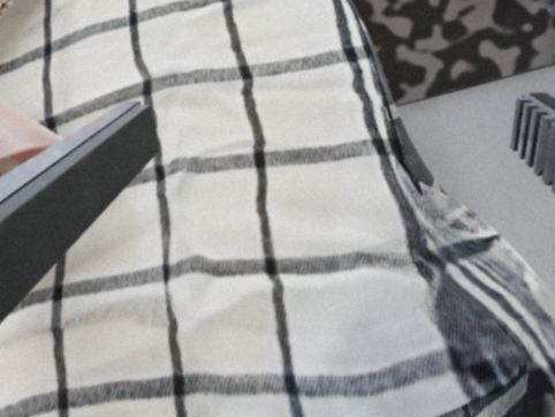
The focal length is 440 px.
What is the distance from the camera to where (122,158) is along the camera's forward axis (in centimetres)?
8.8

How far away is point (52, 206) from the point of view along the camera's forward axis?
0.225ft

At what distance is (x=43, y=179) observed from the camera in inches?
2.71

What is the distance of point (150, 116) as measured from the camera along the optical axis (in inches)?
3.88

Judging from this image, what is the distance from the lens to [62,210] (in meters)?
0.071

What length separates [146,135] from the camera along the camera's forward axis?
0.098 metres

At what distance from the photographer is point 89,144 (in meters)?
0.080
